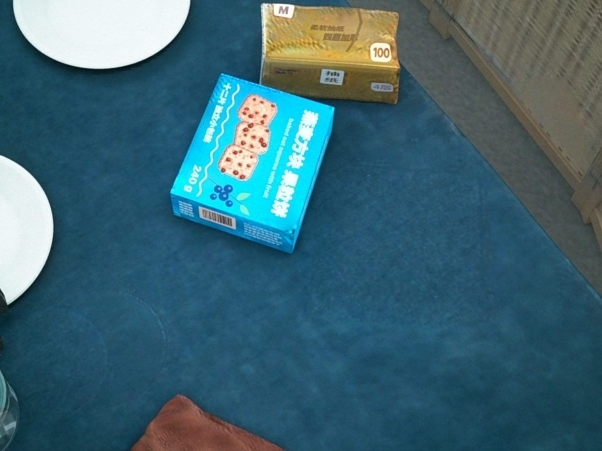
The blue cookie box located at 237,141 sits 112.0cm from the camera.
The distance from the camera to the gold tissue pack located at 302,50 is 116.0cm.
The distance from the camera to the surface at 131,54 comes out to 121.0cm.
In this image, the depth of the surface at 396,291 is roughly 110.7cm.
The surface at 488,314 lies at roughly 110.0cm from the camera.
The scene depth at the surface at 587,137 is 187.1cm.
